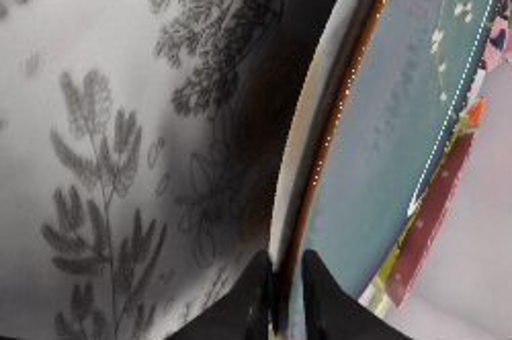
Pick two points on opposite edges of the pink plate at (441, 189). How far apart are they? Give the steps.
Physical span ≈ 17.9 cm
Edge pixels: (391, 300), (471, 123)
Span in pixels = √((471 − 391)² + (300 − 123)²) = 194 px
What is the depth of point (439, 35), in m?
0.228
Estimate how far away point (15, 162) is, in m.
0.068
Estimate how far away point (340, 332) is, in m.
0.081
